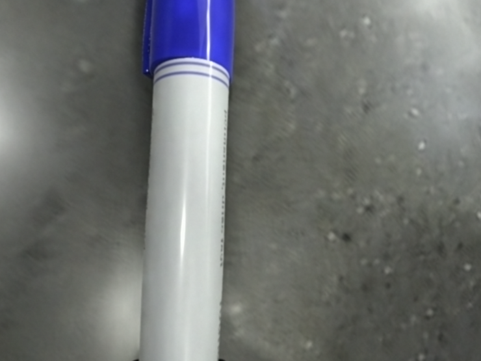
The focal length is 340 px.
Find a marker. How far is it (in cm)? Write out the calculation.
Pixel: (177, 171)
Opposite edges: (141, 305), (220, 308)
Span in the image = sqrt((220 - 141)**2 + (308 - 305)**2) = 79 px
True span ~ 1.5 cm
Depth = focal length * true span / span in the image = 340 * 1.5 / 79 = 6.5 cm
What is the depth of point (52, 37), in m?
0.085
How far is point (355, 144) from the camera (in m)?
0.113
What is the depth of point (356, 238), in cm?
11.2
